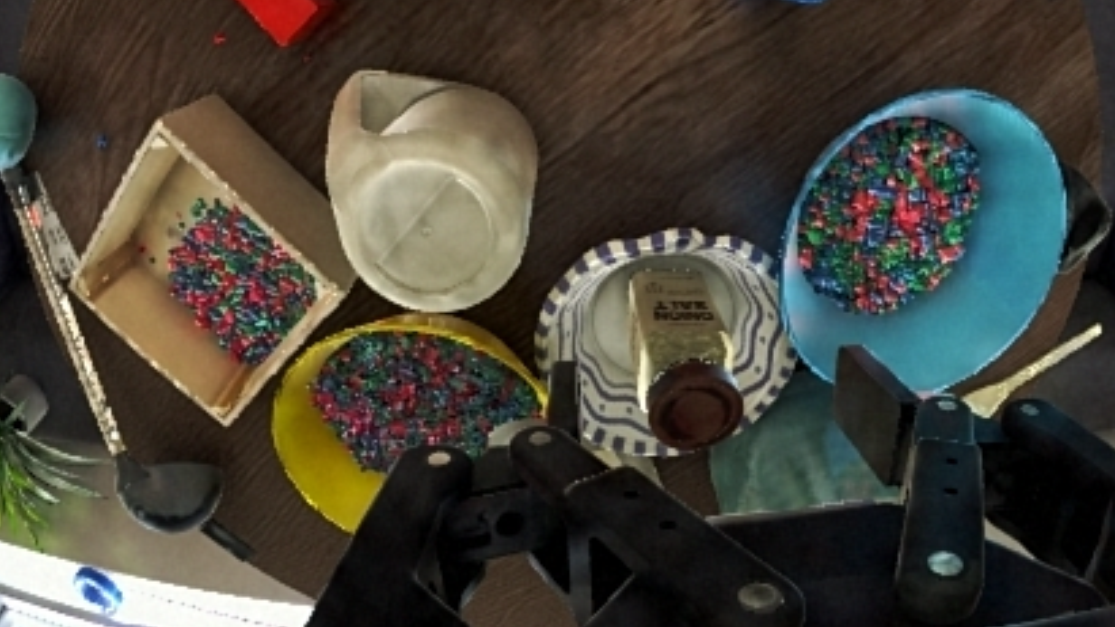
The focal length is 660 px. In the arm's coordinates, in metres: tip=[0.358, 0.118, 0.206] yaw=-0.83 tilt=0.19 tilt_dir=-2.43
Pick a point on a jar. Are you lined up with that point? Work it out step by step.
Jar: pixel (682, 299)
Spot straight below the gripper: (638, 161)
Gap right in the image ≈ 0.018 m
Gap up in the image ≈ -0.061 m
Image right, in the arm's axes = (cos(yaw), sin(yaw)) = (cos(-0.83), sin(-0.83)) = (0.675, -0.738)
Image up, in the arm's axes = (-sin(yaw), cos(yaw)) = (0.738, 0.675)
Move = gap right × image right + gap up × image up = 0.018 × (0.675, -0.738) + (-0.061) × (0.738, 0.675) = (-0.033, -0.054) m
Target = tip + move = (0.358, 0.118) + (-0.033, -0.054) = (0.325, 0.064) m
Distance to move = √((-0.033)² + (-0.054)²) = 0.063 m
Lined up (within 0.02 m)? 0.063 ≥ 0.02, so no
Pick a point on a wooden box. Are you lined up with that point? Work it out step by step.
Wooden box: pixel (215, 210)
Spot straight below the gripper: (638, 161)
Gap right in the image ≈ -0.246 m
Gap up in the image ≈ -0.008 m
Image right, in the arm's axes = (cos(yaw), sin(yaw)) = (cos(-0.83), sin(-0.83)) = (0.675, -0.738)
Image up, in the arm's axes = (-sin(yaw), cos(yaw)) = (0.738, 0.675)
Move = gap right × image right + gap up × image up = -0.246 × (0.675, -0.738) + (-0.008) × (0.738, 0.675) = (-0.172, 0.176) m
Target = tip + move = (0.358, 0.118) + (-0.172, 0.176) = (0.186, 0.294) m
Distance to move = √((-0.172)² + 0.176²) = 0.246 m
Lined up (within 0.02 m)? 0.246 ≥ 0.02, so no
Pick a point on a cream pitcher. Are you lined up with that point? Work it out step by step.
Cream pitcher: pixel (419, 237)
Spot straight below the gripper: (638, 161)
Gap right in the image ≈ -0.096 m
Gap up in the image ≈ 0.005 m (as if seen from straight overhead; perspective puts the point's pixel below the landing spot)
Image right, in the arm's axes = (cos(yaw), sin(yaw)) = (cos(-0.83), sin(-0.83)) = (0.675, -0.738)
Image up, in the arm's axes = (-sin(yaw), cos(yaw)) = (0.738, 0.675)
Move = gap right × image right + gap up × image up = -0.096 × (0.675, -0.738) + 0.005 × (0.738, 0.675) = (-0.061, 0.074) m
Target = tip + move = (0.358, 0.118) + (-0.061, 0.074) = (0.297, 0.192) m
Distance to move = √((-0.061)² + 0.074²) = 0.096 m
Lined up (within 0.02 m)? 0.096 ≥ 0.02, so no
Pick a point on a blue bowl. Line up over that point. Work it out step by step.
Blue bowl: pixel (896, 232)
Spot straight below the gripper: (638, 161)
Gap right in the image ≈ 0.143 m
Gap up in the image ≈ -0.033 m
Image right, in the arm's axes = (cos(yaw), sin(yaw)) = (cos(-0.83), sin(-0.83)) = (0.675, -0.738)
Image up, in the arm's axes = (-sin(yaw), cos(yaw)) = (0.738, 0.675)
Move = gap right × image right + gap up × image up = 0.143 × (0.675, -0.738) + (-0.033) × (0.738, 0.675) = (0.072, -0.128) m
Target = tip + move = (0.358, 0.118) + (0.072, -0.128) = (0.430, -0.010) m
Distance to move = √(0.072² + (-0.128)²) = 0.147 m
Already lined up (within 0.02 m)? 0.147 ≥ 0.02, so no
